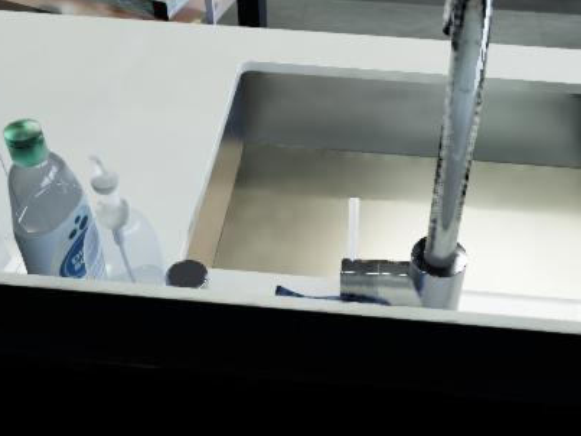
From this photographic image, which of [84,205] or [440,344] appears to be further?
[84,205]

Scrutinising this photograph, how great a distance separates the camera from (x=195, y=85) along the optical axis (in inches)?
41.18

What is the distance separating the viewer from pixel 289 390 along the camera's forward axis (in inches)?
29.86

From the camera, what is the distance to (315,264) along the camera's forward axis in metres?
1.04

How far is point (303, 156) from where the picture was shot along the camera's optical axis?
1.19 meters

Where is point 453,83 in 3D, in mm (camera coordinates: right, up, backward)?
(122, 100, -534)

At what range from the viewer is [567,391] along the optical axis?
2.277ft

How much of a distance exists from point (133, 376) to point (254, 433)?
0.514 feet

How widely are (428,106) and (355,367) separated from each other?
0.54 metres

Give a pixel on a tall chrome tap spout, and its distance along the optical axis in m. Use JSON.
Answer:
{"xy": [457, 124], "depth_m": 0.548}

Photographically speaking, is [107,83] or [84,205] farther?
[107,83]

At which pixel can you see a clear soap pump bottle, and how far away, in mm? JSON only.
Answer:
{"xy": [124, 241], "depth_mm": 682}

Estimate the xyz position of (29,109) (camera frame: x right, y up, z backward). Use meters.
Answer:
(-0.358, 0.150, -1.013)

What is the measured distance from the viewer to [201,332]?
2.278ft

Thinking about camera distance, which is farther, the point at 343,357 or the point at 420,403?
the point at 420,403

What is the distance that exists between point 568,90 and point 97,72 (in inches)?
27.35

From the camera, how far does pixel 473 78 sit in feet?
1.73

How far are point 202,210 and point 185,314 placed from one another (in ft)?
0.92

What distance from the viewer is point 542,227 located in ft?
3.54
